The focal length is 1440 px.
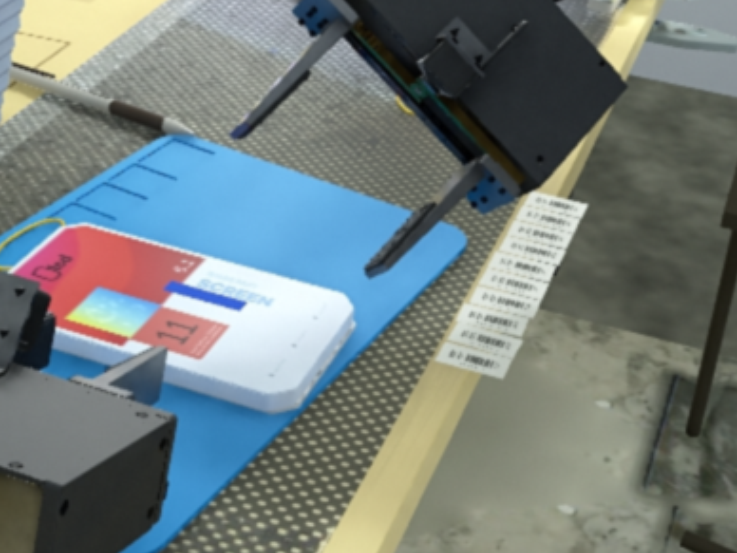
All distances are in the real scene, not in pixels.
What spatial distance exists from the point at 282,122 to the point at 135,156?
0.105 m

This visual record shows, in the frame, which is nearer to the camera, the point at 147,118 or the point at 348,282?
the point at 348,282

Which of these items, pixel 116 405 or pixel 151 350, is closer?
pixel 116 405

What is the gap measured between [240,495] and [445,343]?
0.152m

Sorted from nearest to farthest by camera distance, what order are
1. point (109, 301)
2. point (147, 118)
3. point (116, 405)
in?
1. point (116, 405)
2. point (109, 301)
3. point (147, 118)

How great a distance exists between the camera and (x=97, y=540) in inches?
19.42

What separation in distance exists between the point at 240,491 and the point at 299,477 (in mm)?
27

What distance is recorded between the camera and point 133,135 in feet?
2.897

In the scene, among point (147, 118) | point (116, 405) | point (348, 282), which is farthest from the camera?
point (147, 118)

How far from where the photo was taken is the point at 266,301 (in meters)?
0.714

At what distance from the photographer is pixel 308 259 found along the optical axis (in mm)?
772

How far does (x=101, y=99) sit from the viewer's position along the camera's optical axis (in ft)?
2.947

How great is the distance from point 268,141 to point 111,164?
9.9cm

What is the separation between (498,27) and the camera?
0.734m

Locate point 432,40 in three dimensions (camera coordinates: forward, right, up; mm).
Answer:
(718, 32, 118)

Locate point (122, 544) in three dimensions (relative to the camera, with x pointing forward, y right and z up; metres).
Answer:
(0.515, -0.086, -0.094)

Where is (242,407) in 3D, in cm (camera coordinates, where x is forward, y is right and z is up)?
(66.3, -5.8, -6.0)

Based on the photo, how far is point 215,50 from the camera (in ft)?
3.266

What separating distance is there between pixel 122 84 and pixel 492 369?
1.194 feet

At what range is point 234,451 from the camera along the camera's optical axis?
2.091 feet

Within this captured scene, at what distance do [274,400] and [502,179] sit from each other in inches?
6.53

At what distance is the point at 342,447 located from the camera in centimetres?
65.1
